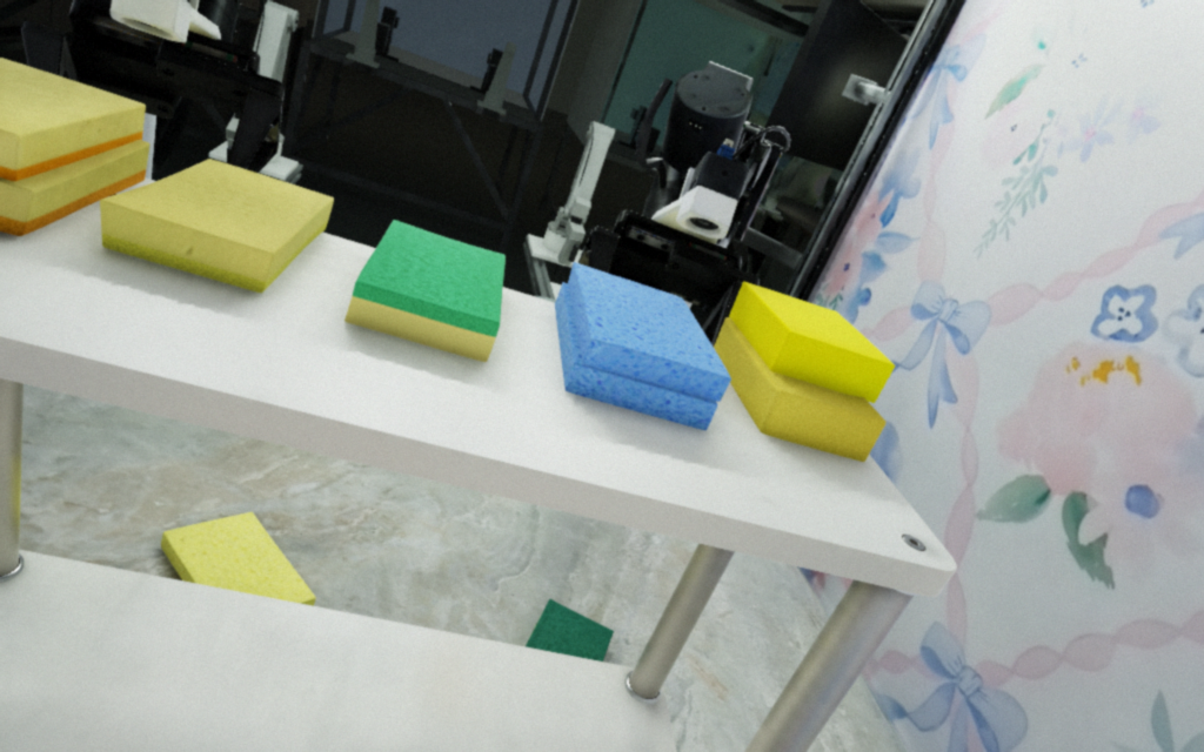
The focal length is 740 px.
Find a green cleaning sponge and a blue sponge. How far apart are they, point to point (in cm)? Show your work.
Green cleaning sponge: pixel (466, 300), depth: about 35.3 cm
Blue sponge: pixel (644, 348), depth: about 35.5 cm
Offset in the image plane: about 8.9 cm
Depth offset = 35.5 - 35.3 = 0.2 cm
Total distance = sqrt(offset in the image plane^2 + depth offset^2) = sqrt(8.9^2 + 0.2^2) = 8.9 cm
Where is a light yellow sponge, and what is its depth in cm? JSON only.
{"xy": [221, 201], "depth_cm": 35.4}
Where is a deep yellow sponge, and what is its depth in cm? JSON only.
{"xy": [794, 410], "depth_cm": 38.8}
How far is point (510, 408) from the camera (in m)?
0.32
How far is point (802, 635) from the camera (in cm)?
83.9
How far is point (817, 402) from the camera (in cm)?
38.8
